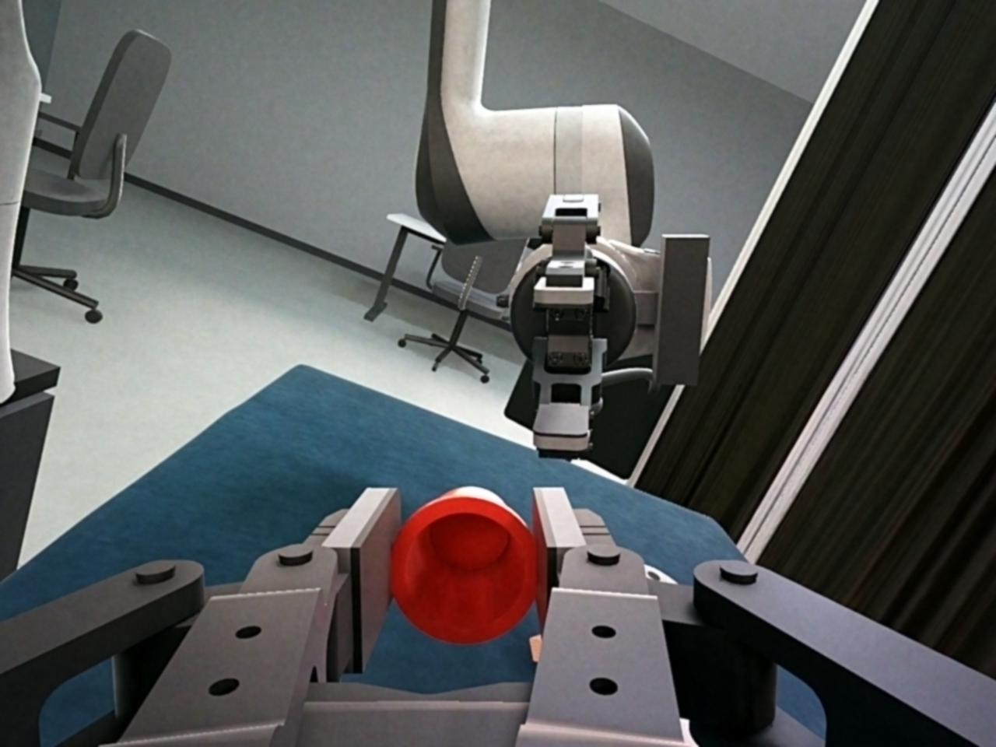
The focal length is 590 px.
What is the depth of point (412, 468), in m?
0.596
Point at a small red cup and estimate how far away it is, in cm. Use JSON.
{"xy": [469, 577], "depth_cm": 14.5}
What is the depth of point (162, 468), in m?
0.438
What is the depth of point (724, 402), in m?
1.196
